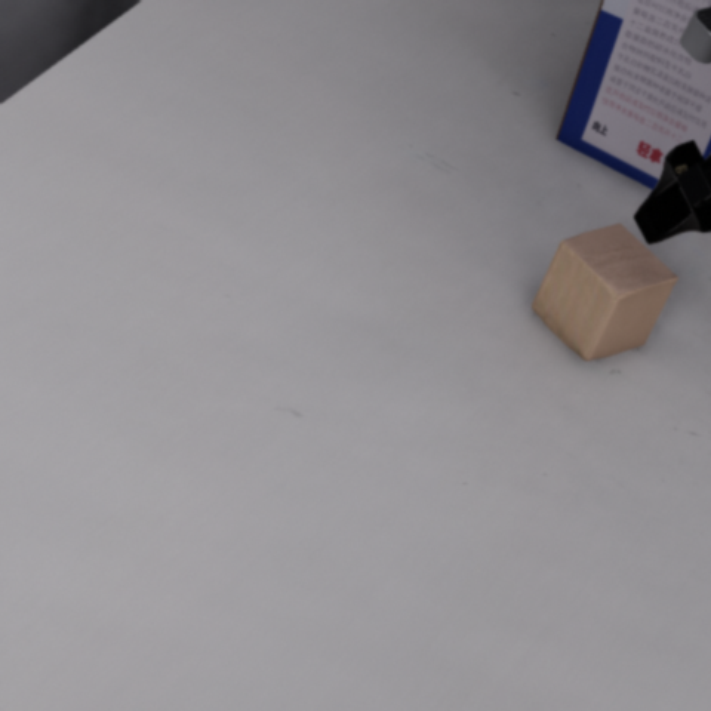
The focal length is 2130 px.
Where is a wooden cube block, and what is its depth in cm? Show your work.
Location: (582, 286)
Endpoints: (559, 338), (645, 246)
Apparent span = sqrt((645 - 559)^2 + (338 - 246)^2) = 126 px
Physical span: about 8.3 cm
Distance = focal length * physical span / apparent span = 2130 * 8.3 / 126 = 140.3 cm
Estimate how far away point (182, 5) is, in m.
1.543
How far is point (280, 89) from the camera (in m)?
1.501
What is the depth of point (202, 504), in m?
1.156
